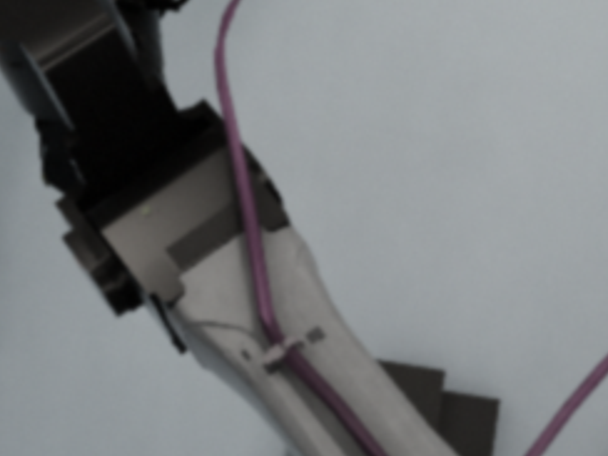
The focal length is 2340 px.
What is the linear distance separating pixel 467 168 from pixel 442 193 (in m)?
0.020

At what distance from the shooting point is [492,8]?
53.17 inches

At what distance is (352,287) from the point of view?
132.7 cm

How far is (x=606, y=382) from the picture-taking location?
1335mm

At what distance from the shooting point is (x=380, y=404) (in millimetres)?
915

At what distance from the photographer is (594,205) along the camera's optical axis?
1345mm

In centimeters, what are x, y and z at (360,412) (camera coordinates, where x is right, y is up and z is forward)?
(2.2, -7.1, 91.3)

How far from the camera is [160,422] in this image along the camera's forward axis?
130.9 centimetres

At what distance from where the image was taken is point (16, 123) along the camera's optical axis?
1318mm

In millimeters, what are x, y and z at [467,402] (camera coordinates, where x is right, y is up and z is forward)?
(90, -96, 1302)

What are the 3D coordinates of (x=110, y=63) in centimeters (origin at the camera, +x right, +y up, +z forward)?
(-7.9, 6.8, 95.7)

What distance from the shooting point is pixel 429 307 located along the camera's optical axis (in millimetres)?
1330

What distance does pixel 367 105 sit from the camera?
1.338 metres
